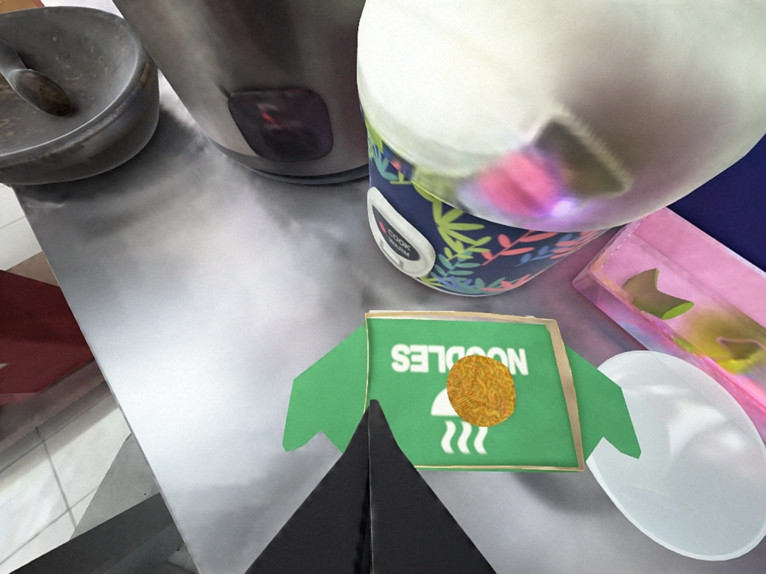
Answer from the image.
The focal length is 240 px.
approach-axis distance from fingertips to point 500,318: 13 cm.
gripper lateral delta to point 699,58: Right: 14 cm.
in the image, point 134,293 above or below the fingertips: Above.
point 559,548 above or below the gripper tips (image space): Below.
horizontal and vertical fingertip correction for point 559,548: Right: 19 cm, down: 25 cm.
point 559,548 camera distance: 25 cm.
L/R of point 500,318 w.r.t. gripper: Right.
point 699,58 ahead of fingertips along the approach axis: 4 cm.
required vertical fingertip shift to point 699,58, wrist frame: Up: 14 cm.
